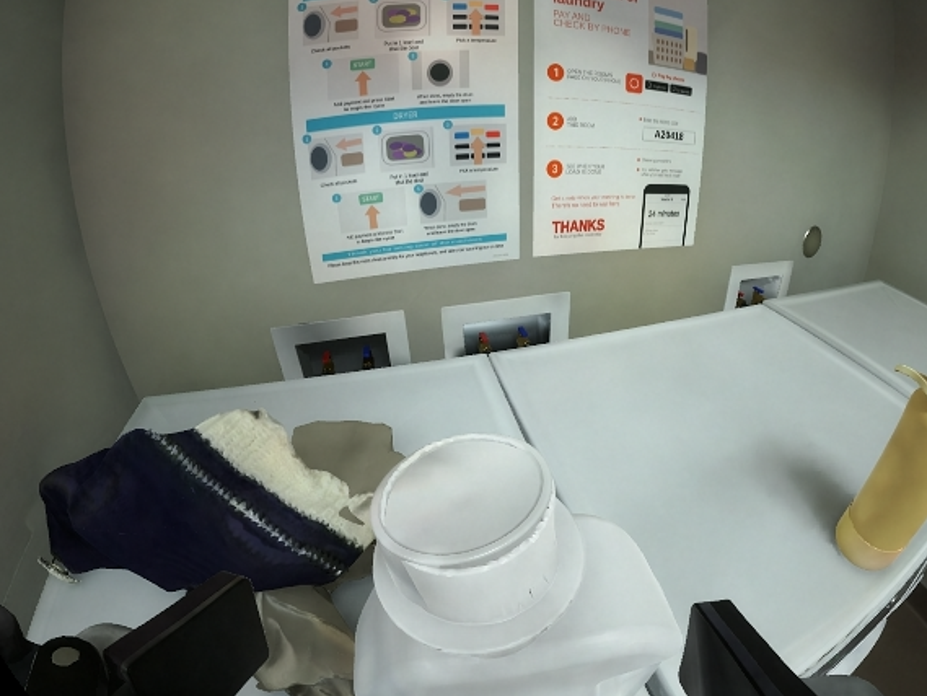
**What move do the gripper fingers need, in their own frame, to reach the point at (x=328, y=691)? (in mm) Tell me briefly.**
Head 146 mm to the left, 229 mm down and 171 mm forward.

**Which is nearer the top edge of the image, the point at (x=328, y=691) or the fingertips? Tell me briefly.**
The fingertips are nearer the top of the image than the point at (x=328, y=691).

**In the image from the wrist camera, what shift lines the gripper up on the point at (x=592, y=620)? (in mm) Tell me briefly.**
The move is 36 mm to the right and 40 mm down.

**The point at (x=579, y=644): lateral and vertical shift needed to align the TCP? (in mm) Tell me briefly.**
You'd go 31 mm to the right and 46 mm down.

